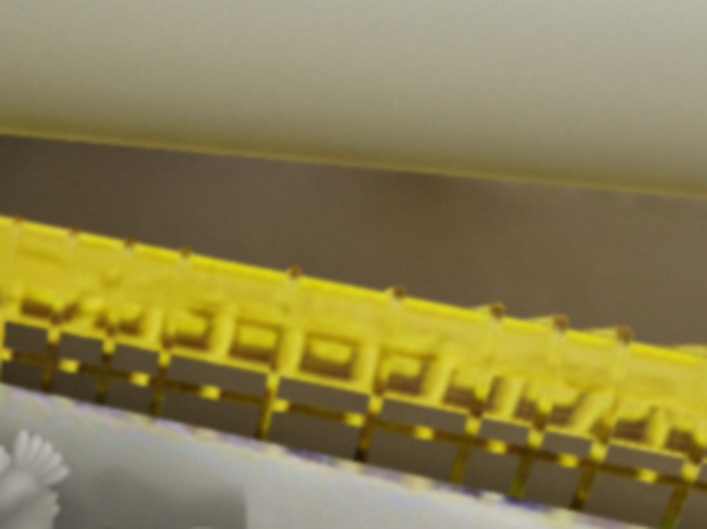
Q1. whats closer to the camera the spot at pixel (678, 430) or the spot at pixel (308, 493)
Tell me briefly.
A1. Going with the spot at pixel (308, 493).

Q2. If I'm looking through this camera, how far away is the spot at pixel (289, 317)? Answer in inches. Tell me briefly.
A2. Roughly 4.7 inches.

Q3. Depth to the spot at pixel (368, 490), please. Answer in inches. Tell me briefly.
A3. Looks like 4.7 inches.

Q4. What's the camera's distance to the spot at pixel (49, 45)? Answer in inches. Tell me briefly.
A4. Approximately 3.8 inches.

